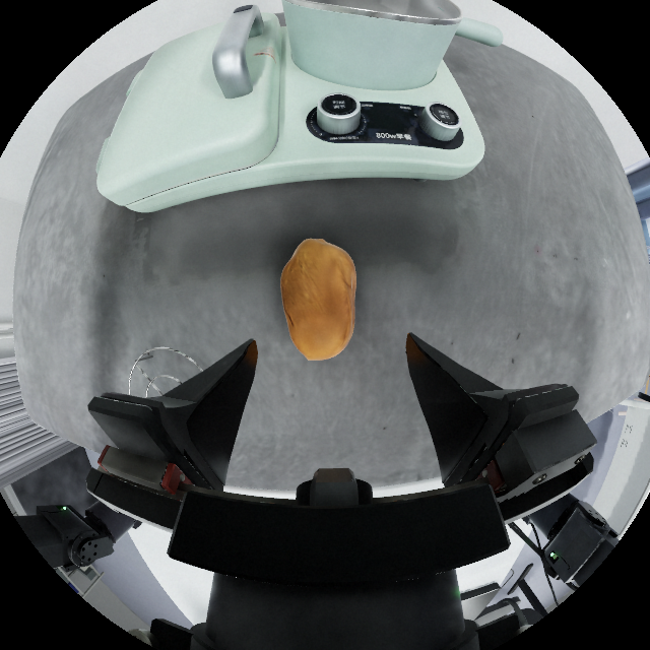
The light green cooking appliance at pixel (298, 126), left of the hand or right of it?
left

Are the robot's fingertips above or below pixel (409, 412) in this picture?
above

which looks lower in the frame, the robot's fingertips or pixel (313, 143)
the robot's fingertips

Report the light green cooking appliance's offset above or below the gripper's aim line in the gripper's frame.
up: 13.2 cm

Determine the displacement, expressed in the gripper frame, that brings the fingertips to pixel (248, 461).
left: 8.3 cm, then down: 16.0 cm, then forward: 1.6 cm

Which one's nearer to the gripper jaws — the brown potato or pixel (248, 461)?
the brown potato

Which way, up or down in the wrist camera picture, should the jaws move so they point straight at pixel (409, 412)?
down

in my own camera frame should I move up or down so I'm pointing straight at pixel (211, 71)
up

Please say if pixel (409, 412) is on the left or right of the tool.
right

